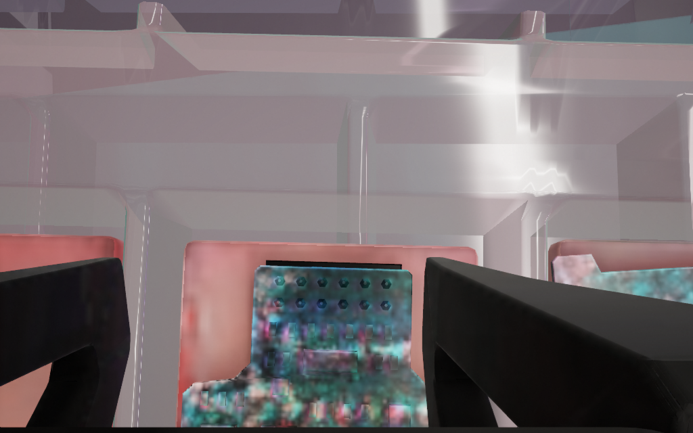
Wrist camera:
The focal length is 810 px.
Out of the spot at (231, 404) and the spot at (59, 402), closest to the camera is the spot at (59, 402).
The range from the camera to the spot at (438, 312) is 9.6 cm.
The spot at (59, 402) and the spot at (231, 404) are 5.4 cm apart.
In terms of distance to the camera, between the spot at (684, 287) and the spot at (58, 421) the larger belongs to the spot at (684, 287).
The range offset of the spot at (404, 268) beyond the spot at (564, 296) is 9.6 cm.
